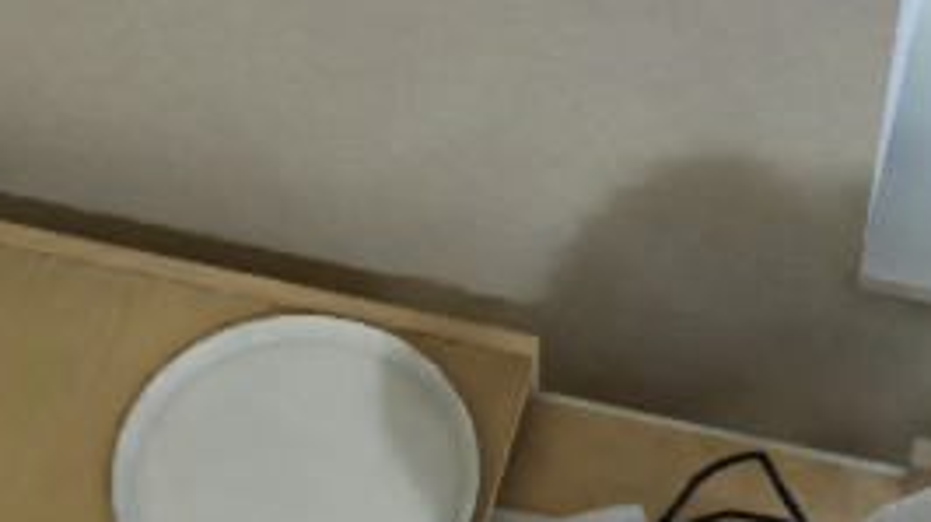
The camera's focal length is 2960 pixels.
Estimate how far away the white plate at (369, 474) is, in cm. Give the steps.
True size ≈ 26.4 cm
Opposite edges: (112, 478), (479, 478)
Size in pixels = 479 − 112 = 367 px
Depth = focal length × true size ÷ size in pixels = 2960 × 26.4 ÷ 367 = 212.9 cm
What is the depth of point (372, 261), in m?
2.370
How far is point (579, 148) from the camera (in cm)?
217.4
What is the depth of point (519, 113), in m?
2.159
